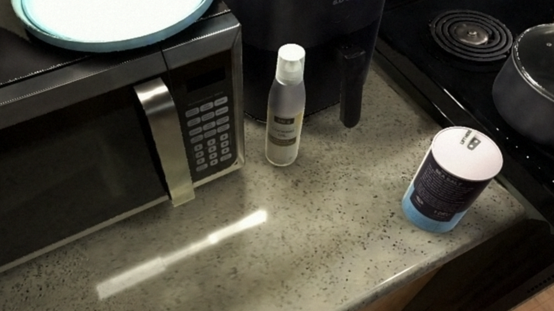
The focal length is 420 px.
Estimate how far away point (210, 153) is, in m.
0.582
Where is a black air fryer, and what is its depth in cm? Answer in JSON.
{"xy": [337, 58], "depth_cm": 62.2}
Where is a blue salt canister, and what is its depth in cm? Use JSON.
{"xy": [435, 195], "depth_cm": 56.0}
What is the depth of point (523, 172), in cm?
62.8
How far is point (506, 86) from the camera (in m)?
0.633
